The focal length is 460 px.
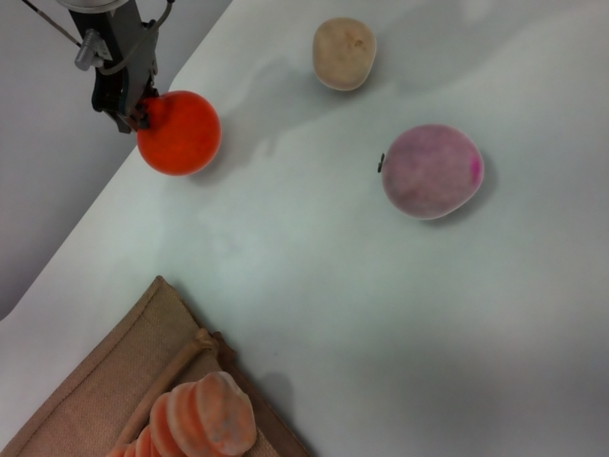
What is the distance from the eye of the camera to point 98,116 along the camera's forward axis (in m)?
0.564

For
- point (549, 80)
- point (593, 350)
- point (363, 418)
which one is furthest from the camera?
point (549, 80)

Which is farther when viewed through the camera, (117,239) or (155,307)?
(117,239)

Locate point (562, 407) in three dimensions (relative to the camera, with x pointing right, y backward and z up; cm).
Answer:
(14.1, -25.4, -9.8)

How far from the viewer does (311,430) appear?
12.60 inches

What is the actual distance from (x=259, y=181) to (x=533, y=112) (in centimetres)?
23.9

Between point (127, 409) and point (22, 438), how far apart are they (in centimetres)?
11.3

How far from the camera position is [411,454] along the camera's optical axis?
0.283 metres

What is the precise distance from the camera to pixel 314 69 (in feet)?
1.347

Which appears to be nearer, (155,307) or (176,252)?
(155,307)

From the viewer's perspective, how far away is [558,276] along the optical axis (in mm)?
281

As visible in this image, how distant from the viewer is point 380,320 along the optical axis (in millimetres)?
327

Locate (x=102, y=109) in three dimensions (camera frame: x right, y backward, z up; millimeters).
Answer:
(-156, -359, 92)

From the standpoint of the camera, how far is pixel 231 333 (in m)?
0.389

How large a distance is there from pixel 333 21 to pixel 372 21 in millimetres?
78

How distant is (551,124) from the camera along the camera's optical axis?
32.2 centimetres

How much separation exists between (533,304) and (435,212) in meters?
0.081
